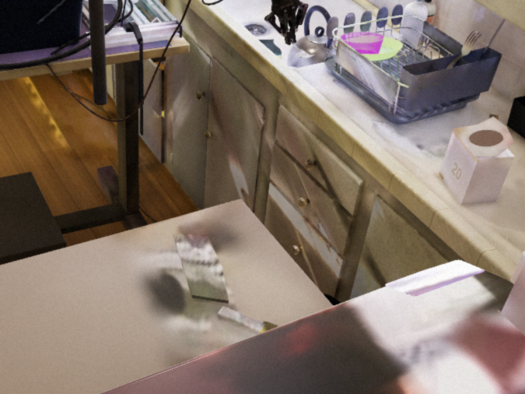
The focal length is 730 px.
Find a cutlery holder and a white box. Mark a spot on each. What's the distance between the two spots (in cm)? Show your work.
Cutlery holder: at (432, 72), depth ≈ 183.4 cm
White box: at (488, 164), depth ≈ 164.5 cm
Gap in the image plane ≈ 27.7 cm
Depth gap = 183.4 − 164.5 = 18.9 cm
Straight-line distance = √(gap in the image plane² + depth gap²) = √(27.7² + 18.9²) = 33.5 cm
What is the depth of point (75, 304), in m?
1.388
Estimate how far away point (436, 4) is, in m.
2.240
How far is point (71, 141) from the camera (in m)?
3.352
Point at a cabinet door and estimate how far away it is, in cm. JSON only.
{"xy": [185, 109], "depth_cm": 275.2}
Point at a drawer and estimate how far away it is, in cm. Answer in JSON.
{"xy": [295, 134], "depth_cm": 209.6}
